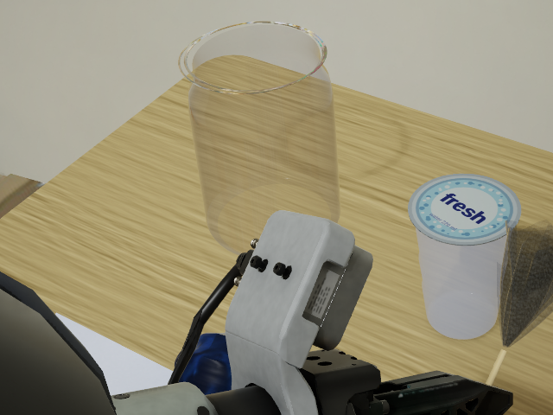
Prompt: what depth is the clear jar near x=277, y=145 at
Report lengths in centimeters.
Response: 78.1 centimetres

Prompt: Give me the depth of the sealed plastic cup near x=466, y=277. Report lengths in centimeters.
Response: 72.8 centimetres

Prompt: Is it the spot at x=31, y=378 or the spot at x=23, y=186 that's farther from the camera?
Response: the spot at x=23, y=186

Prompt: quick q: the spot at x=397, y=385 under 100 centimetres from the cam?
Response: yes

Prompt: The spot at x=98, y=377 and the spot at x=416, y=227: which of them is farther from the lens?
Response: the spot at x=416, y=227

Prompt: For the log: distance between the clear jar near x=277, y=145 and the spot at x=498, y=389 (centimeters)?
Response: 32.8 centimetres

